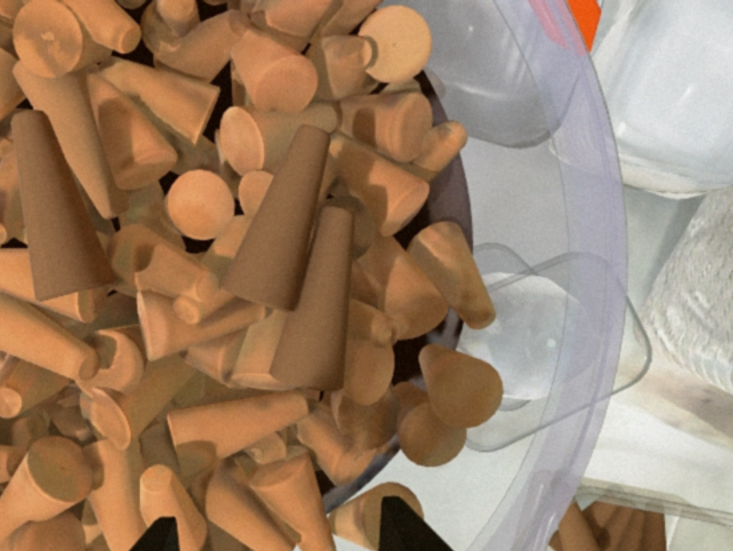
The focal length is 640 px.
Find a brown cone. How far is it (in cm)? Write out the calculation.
Location: (71, 244)
Endpoints: (31, 111), (75, 292)
Apparent size = √((75 − 31)² + (292 − 111)²) = 186 px
True size ≈ 4.0 cm
Depth = focal length × true size ÷ apparent size = 640 × 4.0 ÷ 186 = 13.8 cm
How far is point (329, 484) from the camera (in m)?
0.198
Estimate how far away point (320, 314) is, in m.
0.139
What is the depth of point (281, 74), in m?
0.147
